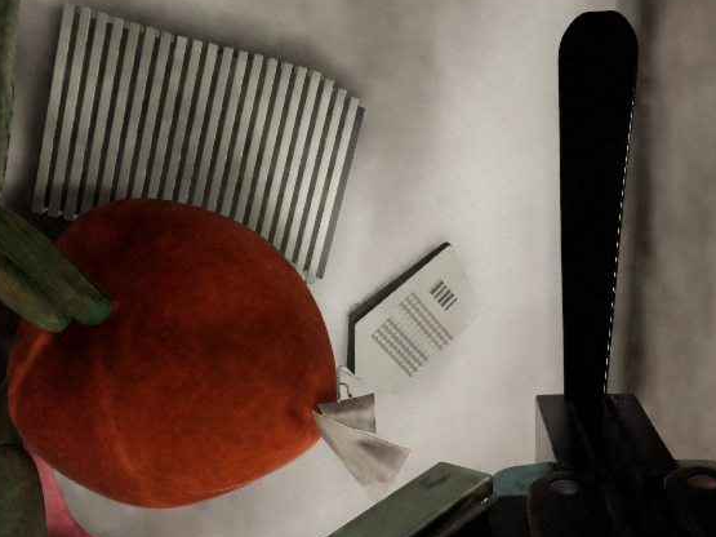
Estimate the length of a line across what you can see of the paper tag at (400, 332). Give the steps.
Actual span ≈ 3.0 cm
Opposite edges: (373, 295), (426, 366)
Span in the image = √((426 - 373)² + (366 - 295)²) = 89 px
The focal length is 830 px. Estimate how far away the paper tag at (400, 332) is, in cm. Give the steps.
Distance = focal length × actual span / span in the image = 830 × 3.0 / 89 = 28.0 cm
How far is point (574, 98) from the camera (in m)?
0.147
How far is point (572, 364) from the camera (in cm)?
16.3
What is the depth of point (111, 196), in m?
0.232
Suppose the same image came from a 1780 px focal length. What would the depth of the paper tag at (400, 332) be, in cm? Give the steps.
Distance = focal length × actual span / span in the image = 1780 × 3.0 / 89 = 60.0 cm
